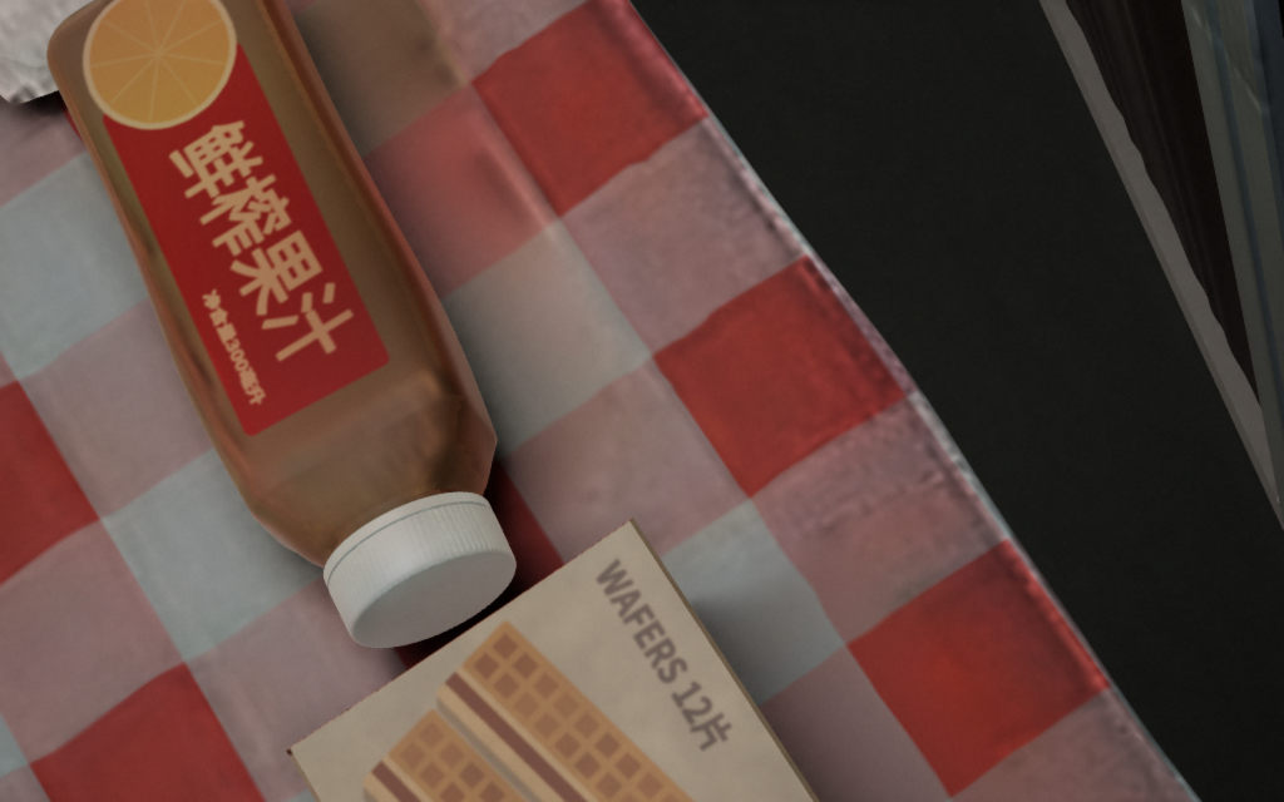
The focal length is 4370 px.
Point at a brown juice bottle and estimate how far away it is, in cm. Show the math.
Pixel: (265, 341)
Edge pixels: (153, 308), (384, 204)
Span in the image = sqrt((384 - 153)^2 + (308 - 204)^2) = 253 px
Actual span ≈ 5.5 cm
Distance = focal length * actual span / span in the image = 4370 * 5.5 / 253 = 95.0 cm
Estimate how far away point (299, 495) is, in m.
0.916
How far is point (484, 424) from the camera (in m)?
0.934
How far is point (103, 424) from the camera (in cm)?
97.7
